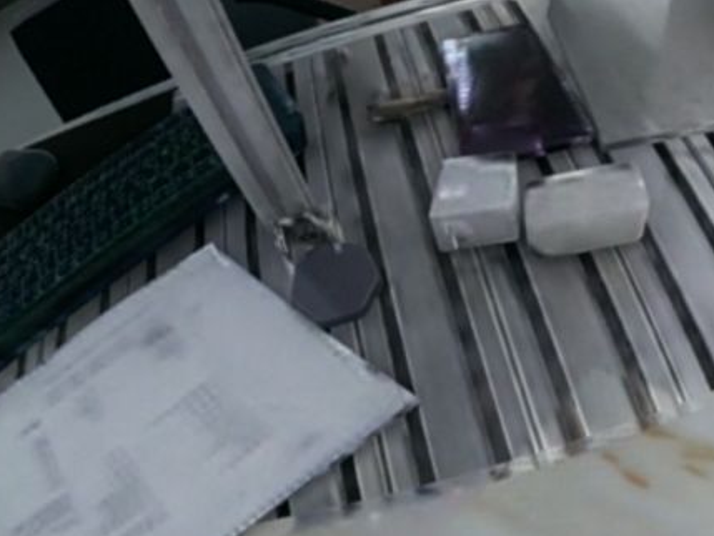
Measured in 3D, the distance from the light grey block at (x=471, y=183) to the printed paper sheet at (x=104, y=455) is 10.9 inches.
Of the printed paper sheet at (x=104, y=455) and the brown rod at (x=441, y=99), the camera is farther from the brown rod.
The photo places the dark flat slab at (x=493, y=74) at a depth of 16.4 inches.
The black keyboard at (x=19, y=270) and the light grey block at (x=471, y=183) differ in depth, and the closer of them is the light grey block.
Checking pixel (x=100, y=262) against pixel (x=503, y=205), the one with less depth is pixel (x=503, y=205).
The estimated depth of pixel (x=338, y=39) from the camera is 19.6 inches.
